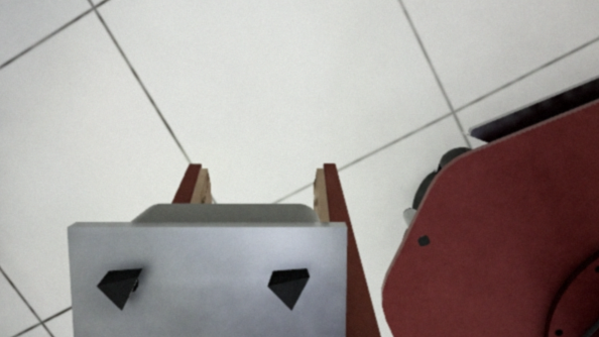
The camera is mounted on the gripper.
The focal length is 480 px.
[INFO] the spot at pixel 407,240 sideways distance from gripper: right by 13.9 centimeters
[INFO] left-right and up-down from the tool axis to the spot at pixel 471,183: right by 20.2 centimeters, then down by 20.6 centimeters
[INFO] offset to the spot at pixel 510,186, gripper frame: right by 24.4 centimeters, then down by 20.9 centimeters, then forward by 30.8 centimeters
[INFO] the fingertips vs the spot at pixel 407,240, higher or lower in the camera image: higher
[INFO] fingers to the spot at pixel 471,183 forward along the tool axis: 31.0 centimeters
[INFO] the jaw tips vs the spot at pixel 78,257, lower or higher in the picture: higher
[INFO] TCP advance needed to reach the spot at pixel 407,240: 29.4 centimeters
